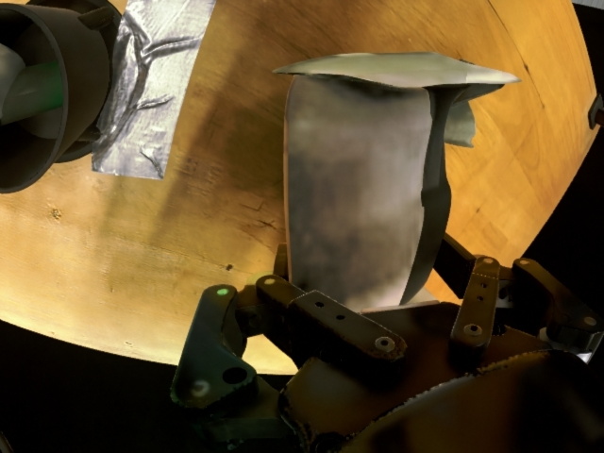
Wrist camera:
Input: What's the z-distance of the spot at (350, 127) from the camera?
Output: 0.098 m
Input: What's the z-distance of the spot at (47, 293) from the camera?
Output: 0.182 m
Input: What's the z-distance of the curved shell near (374, 246) from the camera?
Output: 0.113 m
Input: What's the z-distance of the spot at (582, 60) from the camera?
Output: 0.225 m
Input: What's the z-distance of the spot at (542, 233) from the camera?
Output: 0.429 m
Input: What's the z-distance of the spot at (155, 19) from the camera?
Output: 0.119 m
Input: I need the actual distance from the spot at (542, 233) to the curved shell near (374, 246), not the on-screen one.
Output: 0.523 m
